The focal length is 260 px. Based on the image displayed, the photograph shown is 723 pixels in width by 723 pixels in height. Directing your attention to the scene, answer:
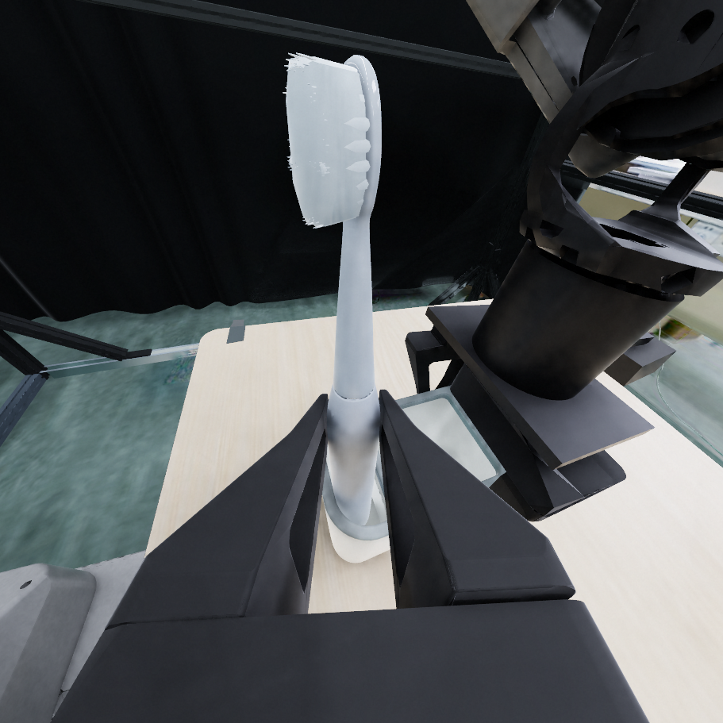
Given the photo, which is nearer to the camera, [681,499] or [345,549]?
[345,549]

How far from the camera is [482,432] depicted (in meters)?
0.129

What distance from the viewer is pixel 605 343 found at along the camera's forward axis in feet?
0.300

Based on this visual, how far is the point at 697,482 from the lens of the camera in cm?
28.2

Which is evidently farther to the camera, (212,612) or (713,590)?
(713,590)

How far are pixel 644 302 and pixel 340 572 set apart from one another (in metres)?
0.261

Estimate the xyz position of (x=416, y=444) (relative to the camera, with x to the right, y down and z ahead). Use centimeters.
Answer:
(1.5, 2.2, 7.0)

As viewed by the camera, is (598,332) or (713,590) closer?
(598,332)

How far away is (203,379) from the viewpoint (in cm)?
34.7

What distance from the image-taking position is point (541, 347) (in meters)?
0.102

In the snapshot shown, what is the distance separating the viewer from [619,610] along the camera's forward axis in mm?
211

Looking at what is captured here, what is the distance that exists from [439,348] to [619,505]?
27.6 centimetres

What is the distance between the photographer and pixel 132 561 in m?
0.528

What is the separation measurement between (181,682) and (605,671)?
0.173 ft

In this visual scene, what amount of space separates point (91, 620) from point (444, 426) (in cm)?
67.5

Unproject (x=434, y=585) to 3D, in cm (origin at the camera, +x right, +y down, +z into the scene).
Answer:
(1.3, 3.8, 4.6)

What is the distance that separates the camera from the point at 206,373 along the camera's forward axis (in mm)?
354
